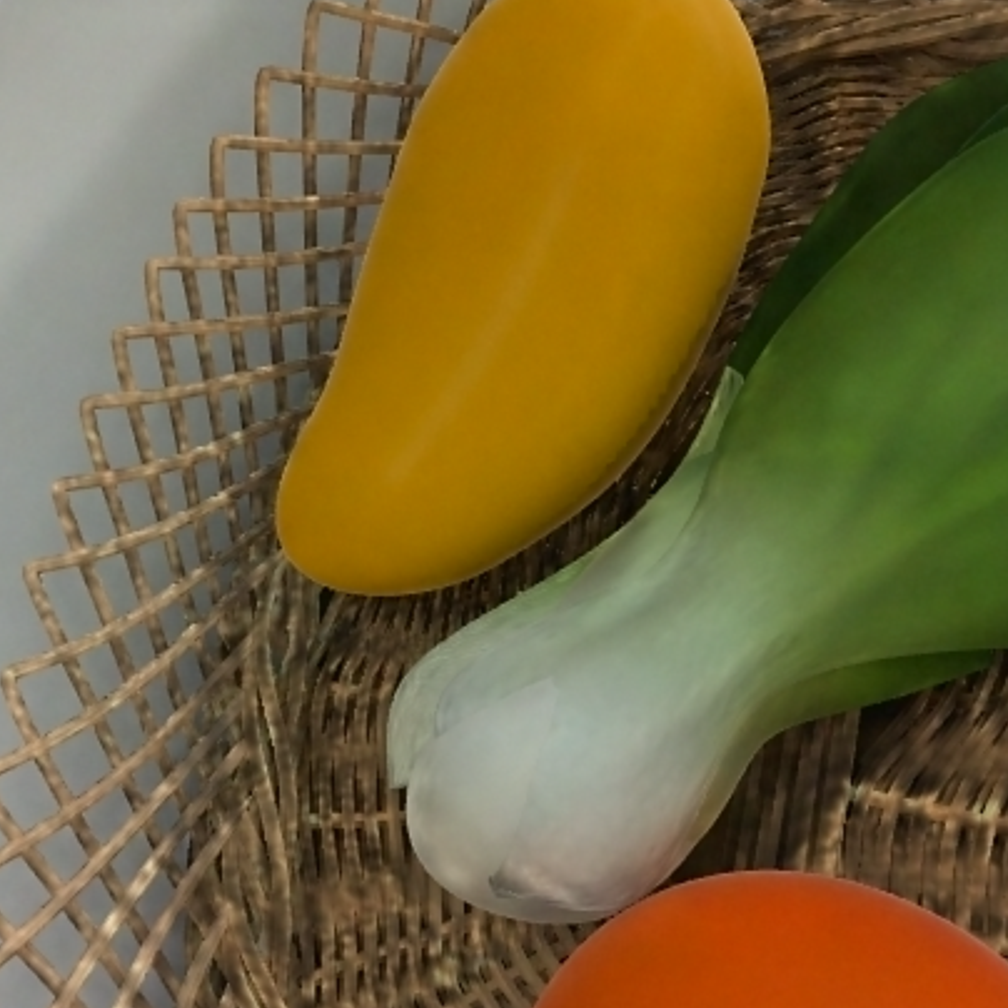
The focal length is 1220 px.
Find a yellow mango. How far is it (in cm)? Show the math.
Location: (437, 397)
Edge pixels: (371, 234), (700, 353)
Size in the image = √((700 - 371)² + (353 - 234)²) = 350 px
True size ≈ 6.2 cm
Depth = focal length × true size / size in the image = 1220 × 6.2 / 350 = 21.6 cm
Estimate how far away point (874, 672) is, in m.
0.185
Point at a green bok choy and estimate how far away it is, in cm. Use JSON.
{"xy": [989, 340], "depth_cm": 17.7}
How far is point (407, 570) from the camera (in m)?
0.206
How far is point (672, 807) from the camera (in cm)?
16.6
